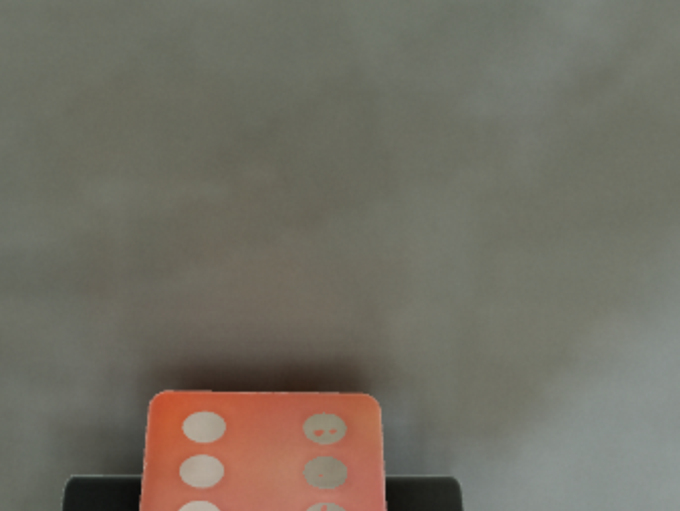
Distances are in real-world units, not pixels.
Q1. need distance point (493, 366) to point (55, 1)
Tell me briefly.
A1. That's roughly 4.2 centimeters.

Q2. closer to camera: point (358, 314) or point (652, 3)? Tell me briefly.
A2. That would be point (652, 3).

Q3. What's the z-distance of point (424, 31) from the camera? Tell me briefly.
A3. I'd say 9.5 centimeters.

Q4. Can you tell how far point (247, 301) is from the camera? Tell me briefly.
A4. Estimated at 11.3 centimeters.

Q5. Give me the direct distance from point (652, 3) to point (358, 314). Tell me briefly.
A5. roughly 3.1 centimeters

